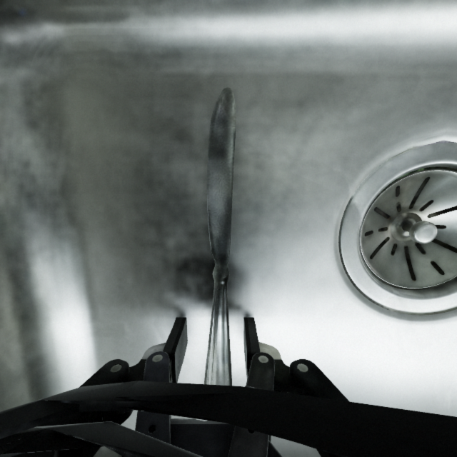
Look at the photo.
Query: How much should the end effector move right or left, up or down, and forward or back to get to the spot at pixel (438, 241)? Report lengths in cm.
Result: 16.1cm to the right; 6.4cm up; 0.8cm forward.
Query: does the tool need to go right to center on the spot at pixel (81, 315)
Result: No.
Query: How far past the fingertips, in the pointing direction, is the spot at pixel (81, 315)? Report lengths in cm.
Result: 0.6cm.
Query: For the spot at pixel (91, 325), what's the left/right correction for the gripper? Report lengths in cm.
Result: 9.6cm to the left.
